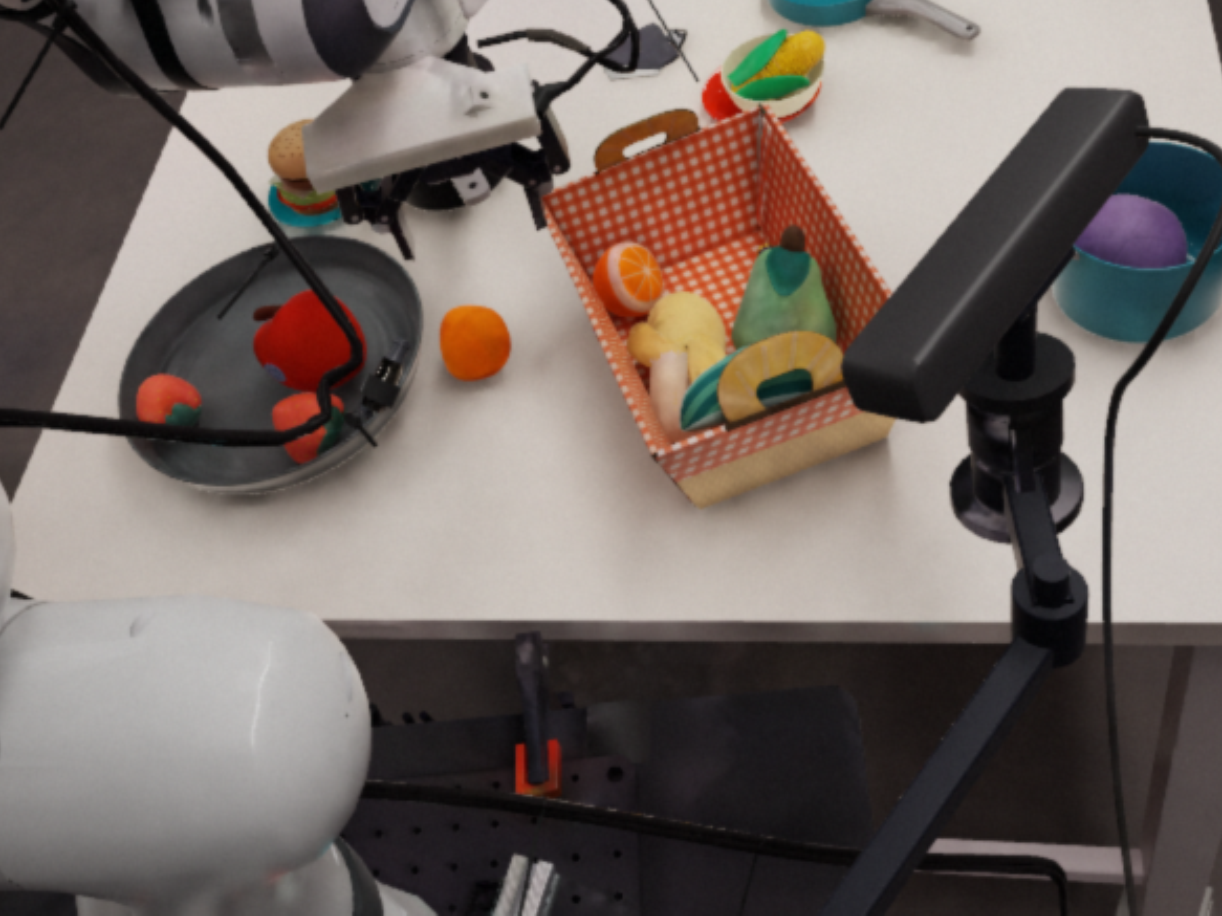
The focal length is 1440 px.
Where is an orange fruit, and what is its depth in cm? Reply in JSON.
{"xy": [470, 344], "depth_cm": 105.0}
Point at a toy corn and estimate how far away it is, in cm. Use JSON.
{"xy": [768, 70], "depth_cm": 113.5}
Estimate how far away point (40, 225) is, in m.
2.641
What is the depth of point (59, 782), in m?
0.502
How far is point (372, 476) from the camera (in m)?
1.050
